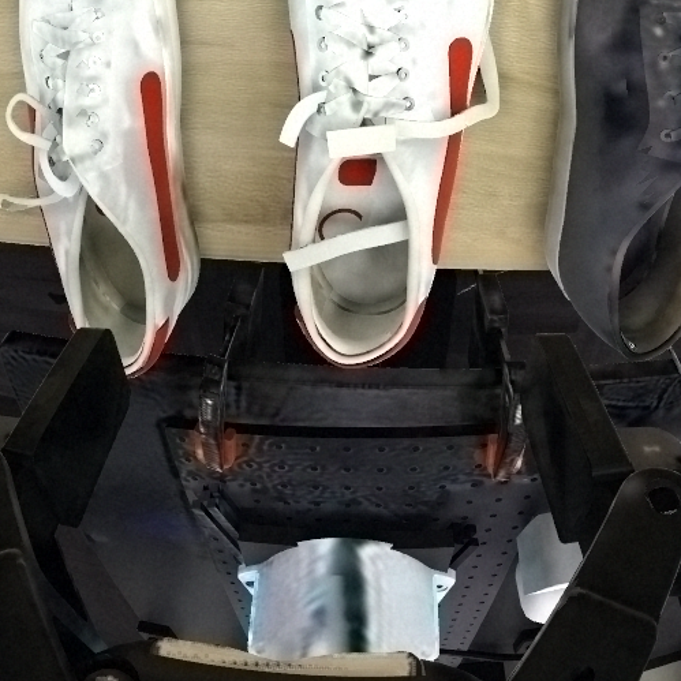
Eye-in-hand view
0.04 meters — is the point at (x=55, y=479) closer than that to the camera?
No.

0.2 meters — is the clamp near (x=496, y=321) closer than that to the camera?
No.

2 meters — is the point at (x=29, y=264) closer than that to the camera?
Yes.

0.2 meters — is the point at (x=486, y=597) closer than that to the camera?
No.

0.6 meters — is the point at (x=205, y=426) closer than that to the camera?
Yes.

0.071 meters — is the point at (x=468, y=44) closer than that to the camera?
No.

